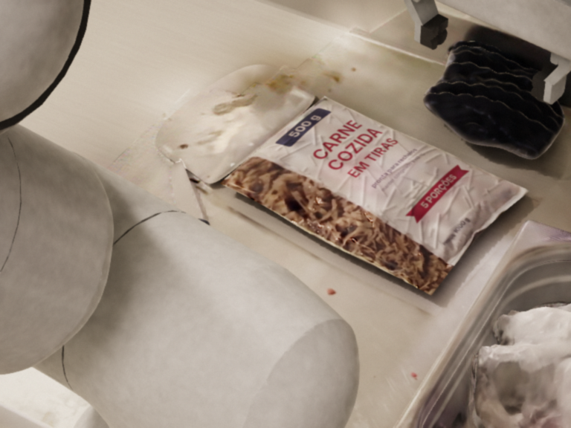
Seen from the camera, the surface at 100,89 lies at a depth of 1.7 m.
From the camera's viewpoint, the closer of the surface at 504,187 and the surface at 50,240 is the surface at 50,240.
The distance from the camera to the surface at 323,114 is 1.6 m.
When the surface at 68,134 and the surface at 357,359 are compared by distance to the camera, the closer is the surface at 357,359.
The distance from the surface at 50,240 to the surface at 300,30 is 1.1 m.
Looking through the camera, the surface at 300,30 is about 1.8 m away.
